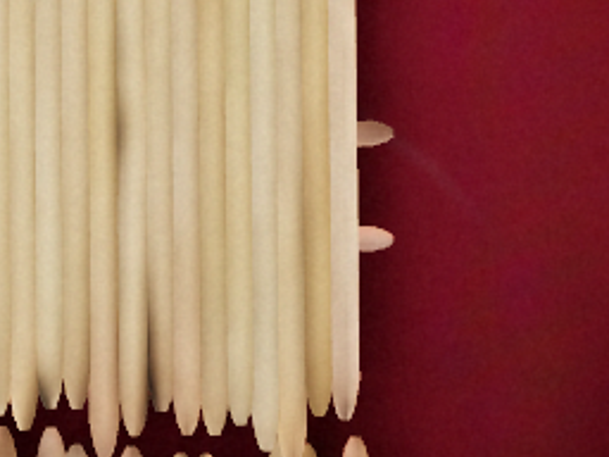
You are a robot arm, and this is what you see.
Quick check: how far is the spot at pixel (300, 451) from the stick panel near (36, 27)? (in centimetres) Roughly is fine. ~4 centimetres
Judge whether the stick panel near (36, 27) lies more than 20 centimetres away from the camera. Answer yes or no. No
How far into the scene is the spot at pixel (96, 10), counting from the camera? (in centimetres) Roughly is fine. Looks like 12 centimetres.
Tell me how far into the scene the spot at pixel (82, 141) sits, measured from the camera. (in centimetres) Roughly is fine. Maybe 12 centimetres.
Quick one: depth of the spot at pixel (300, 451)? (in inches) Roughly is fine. It's 5 inches away.
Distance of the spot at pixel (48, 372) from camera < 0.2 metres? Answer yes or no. Yes
